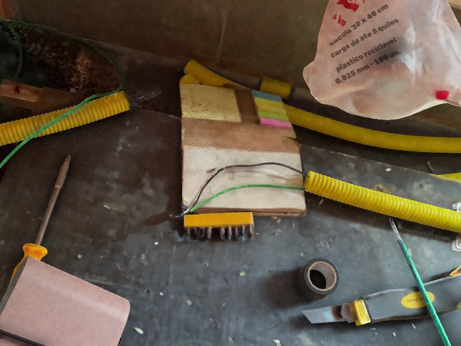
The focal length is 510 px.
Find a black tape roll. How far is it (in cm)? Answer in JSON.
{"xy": [311, 290], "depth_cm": 53.6}
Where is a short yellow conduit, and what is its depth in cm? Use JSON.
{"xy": [104, 110], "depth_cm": 59.9}
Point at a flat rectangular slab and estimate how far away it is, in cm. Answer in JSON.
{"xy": [236, 136], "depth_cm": 62.7}
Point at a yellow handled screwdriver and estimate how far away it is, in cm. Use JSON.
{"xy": [36, 251], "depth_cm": 51.7}
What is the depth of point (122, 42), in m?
0.76
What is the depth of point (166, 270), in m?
0.55
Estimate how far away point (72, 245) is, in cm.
54.7
